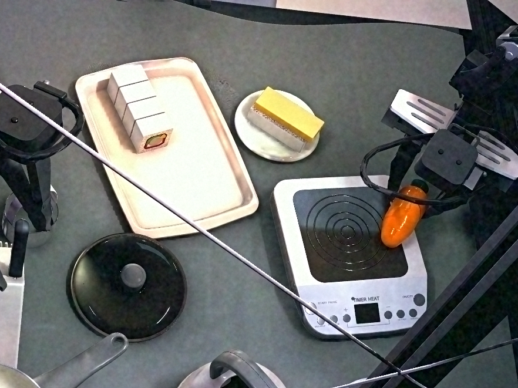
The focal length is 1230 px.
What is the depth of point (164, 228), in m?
1.31
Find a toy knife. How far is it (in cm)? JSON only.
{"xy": [14, 259], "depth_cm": 109.9}
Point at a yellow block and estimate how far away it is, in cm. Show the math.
Position in the image: (302, 121)
Endpoints: (259, 95), (318, 133)
Size in the image = √((318 − 259)² + (133 − 95)²) = 70 px
Actual size ≈ 7.9 cm
Distance from the camera = focal length × actual size / size in the image = 1230 × 7.9 / 70 = 138.8 cm
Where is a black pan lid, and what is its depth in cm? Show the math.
Position in the image: (125, 285)
Endpoints: (72, 273), (186, 300)
Size in the image = √((186 − 72)² + (300 − 273)²) = 117 px
Actual size ≈ 12.1 cm
Distance from the camera = focal length × actual size / size in the image = 1230 × 12.1 / 117 = 127.2 cm
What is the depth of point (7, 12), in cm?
142.0
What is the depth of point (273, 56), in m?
1.48
